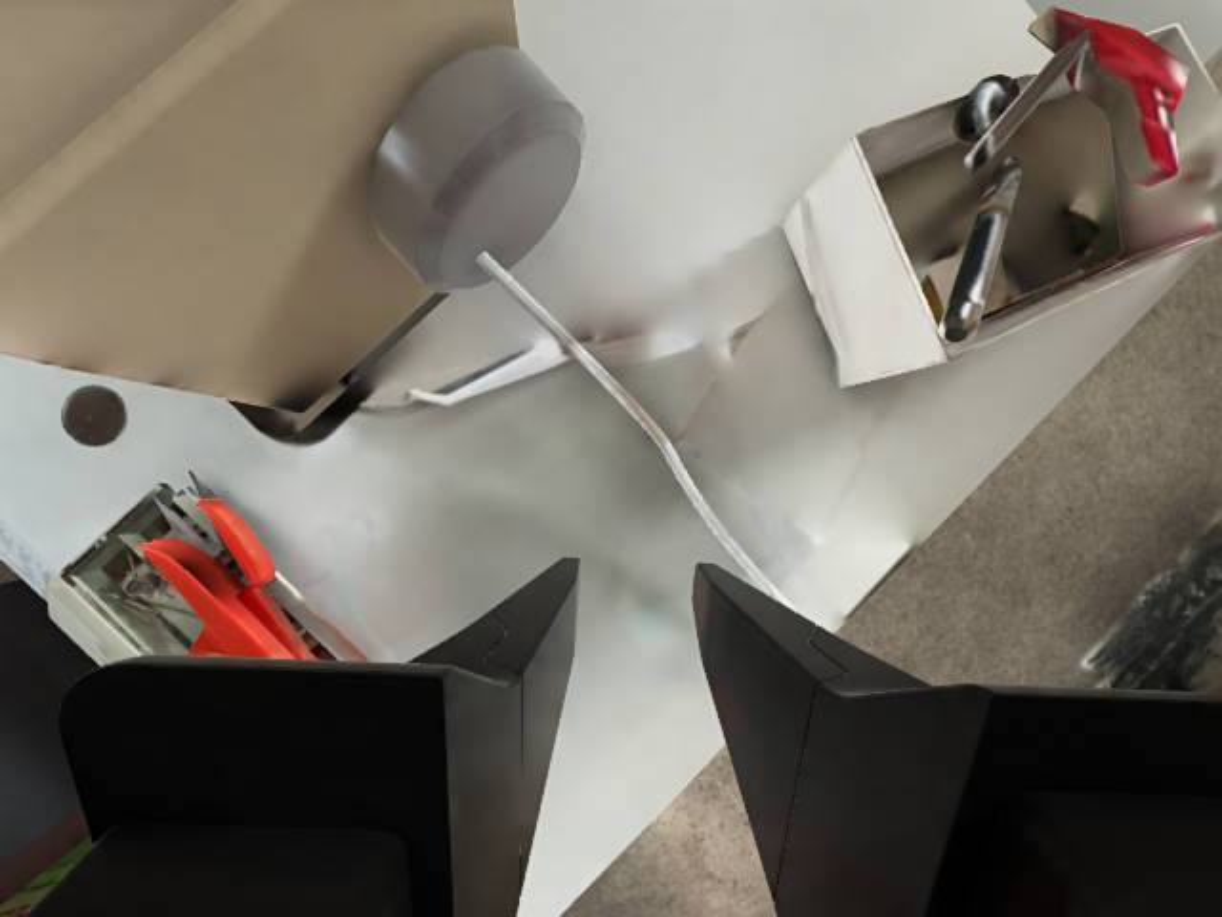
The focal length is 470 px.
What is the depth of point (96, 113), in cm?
7.7
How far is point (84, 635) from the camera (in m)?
0.195
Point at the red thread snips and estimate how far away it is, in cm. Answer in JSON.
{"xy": [247, 614], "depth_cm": 18.0}
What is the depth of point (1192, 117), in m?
0.170
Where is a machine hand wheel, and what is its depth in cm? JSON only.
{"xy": [447, 176], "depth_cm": 10.9}
